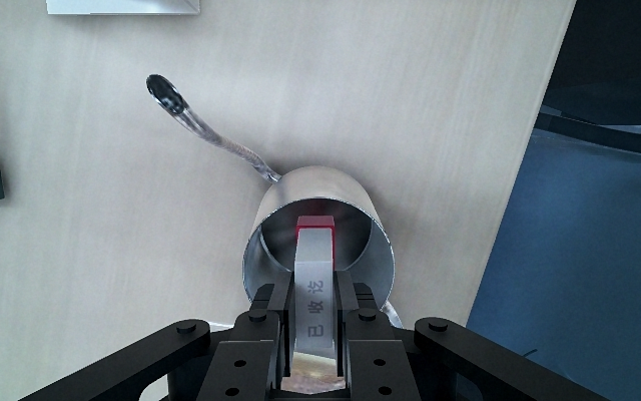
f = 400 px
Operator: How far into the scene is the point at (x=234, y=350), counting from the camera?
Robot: Approximately 86 millimeters
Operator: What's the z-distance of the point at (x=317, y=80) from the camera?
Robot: Approximately 228 millimeters
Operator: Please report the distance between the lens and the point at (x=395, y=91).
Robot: Approximately 230 millimeters
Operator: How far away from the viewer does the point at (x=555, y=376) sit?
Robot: Approximately 85 millimeters
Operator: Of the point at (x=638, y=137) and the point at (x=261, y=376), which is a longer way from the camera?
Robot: The point at (x=638, y=137)
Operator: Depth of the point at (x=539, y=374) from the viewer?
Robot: Approximately 86 millimeters
